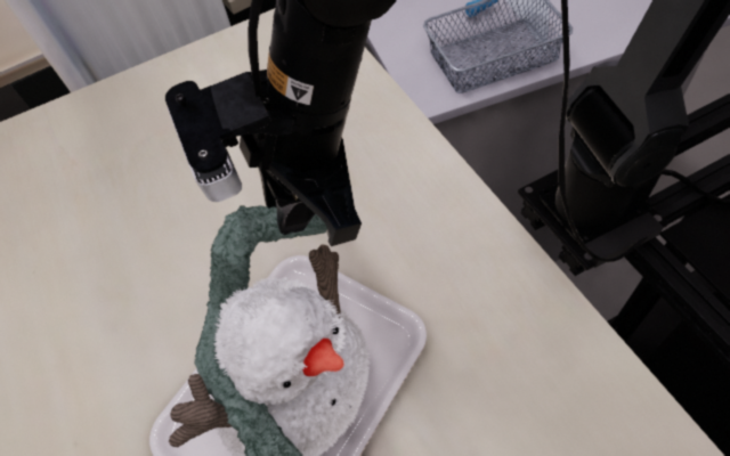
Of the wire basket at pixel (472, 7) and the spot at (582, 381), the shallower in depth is the spot at (582, 381).
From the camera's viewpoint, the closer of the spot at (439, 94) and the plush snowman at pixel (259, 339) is the plush snowman at pixel (259, 339).
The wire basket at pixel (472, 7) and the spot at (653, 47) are 52.8 centimeters apart.
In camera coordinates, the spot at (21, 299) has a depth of 69.3 centimeters.
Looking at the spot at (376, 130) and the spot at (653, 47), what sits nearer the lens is the spot at (653, 47).
